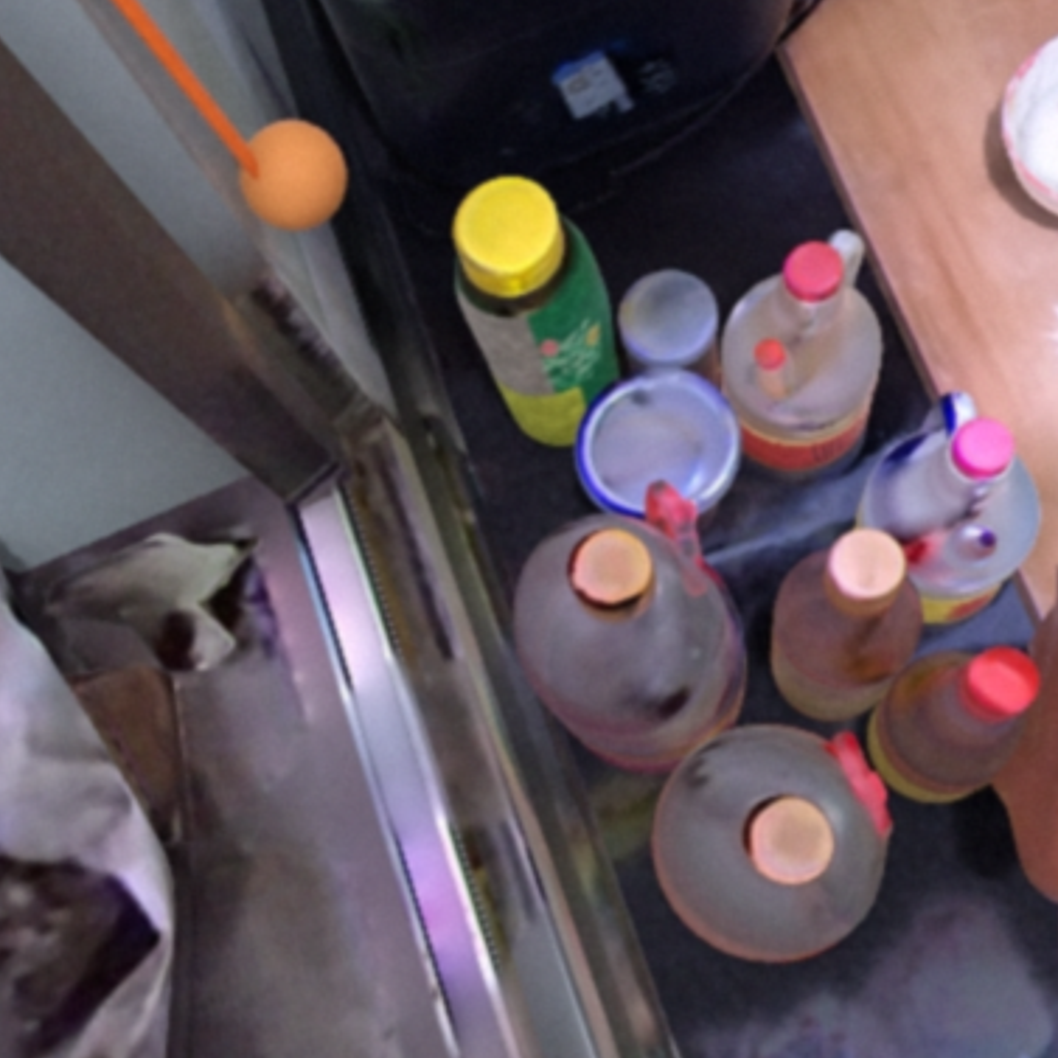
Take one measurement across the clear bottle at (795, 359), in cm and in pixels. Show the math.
True size: about 8.2 cm
Edge pixels: (721, 359), (880, 359)
Apparent size = 880 - 721 = 159 px
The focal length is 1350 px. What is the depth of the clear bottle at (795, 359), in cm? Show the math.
Distance = focal length * true size / apparent size = 1350 * 8.2 / 159 = 69.6 cm
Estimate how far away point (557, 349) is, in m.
0.727
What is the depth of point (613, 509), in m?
0.750
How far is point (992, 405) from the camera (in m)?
0.803
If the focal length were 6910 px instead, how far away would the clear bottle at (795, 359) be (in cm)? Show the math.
Distance = focal length * true size / apparent size = 6910 * 8.2 / 159 = 356.4 cm
